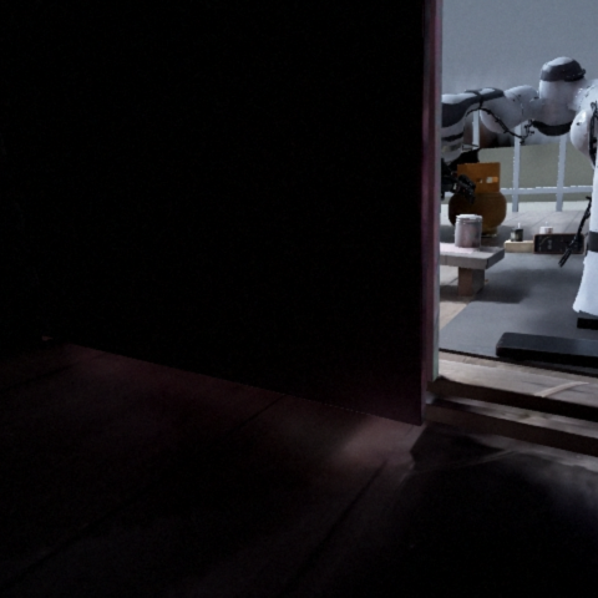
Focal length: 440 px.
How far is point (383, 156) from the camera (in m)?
0.344
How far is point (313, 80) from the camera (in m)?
0.355
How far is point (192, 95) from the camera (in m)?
0.421
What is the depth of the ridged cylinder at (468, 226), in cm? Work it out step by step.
Physical span: about 7.5 cm
Opposite edges: (468, 214), (468, 247)
Span in the image = 247 - 214 = 33 px
Distance from the camera = focal length * physical span / span in the image = 440 * 7.5 / 33 = 100.0 cm
